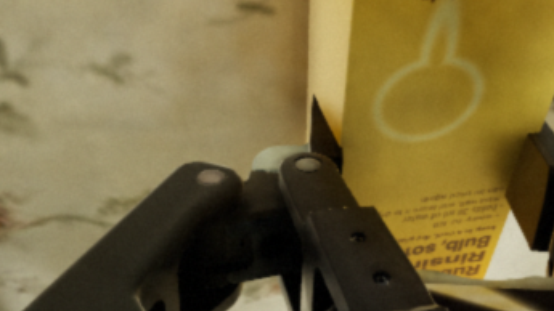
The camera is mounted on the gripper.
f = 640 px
Out of point [492, 209] and point [382, 125], closest to the camera is point [382, 125].
The camera is separated from point [320, 98] by fifteen centimetres.
The camera depth at point [87, 270] is ten centimetres.
